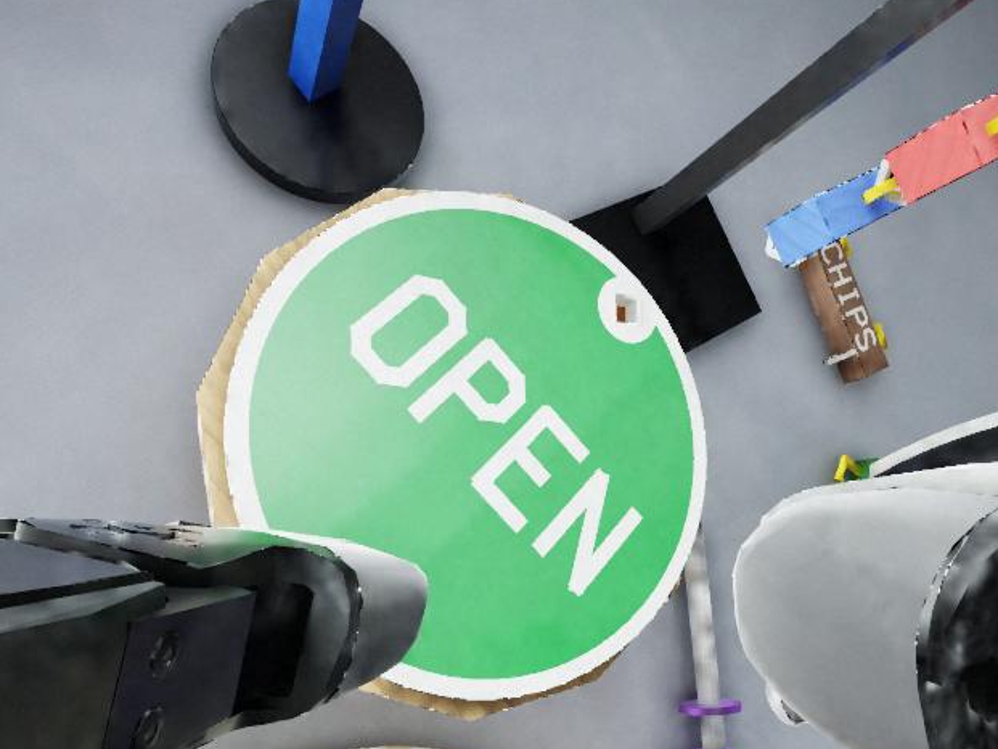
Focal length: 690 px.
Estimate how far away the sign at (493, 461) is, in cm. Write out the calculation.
Actual span ≈ 13.7 cm
Endpoints: (298, 250), (645, 625)
Span in pixels = √((645 - 298)² + (625 - 250)²) = 511 px
Distance = focal length × actual span / span in pixels = 690 × 13.7 / 511 = 18.5 cm
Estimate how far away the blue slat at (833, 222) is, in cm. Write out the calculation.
Actual span ≈ 1.4 cm
Endpoints: (819, 194), (842, 238)
Span in pixels = √((842 - 819)² + (238 - 194)²) = 50 px
Distance = focal length × actual span / span in pixels = 690 × 1.4 / 50 = 19.3 cm
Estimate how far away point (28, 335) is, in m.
0.213
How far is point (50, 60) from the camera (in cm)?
22.6
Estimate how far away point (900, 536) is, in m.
0.062
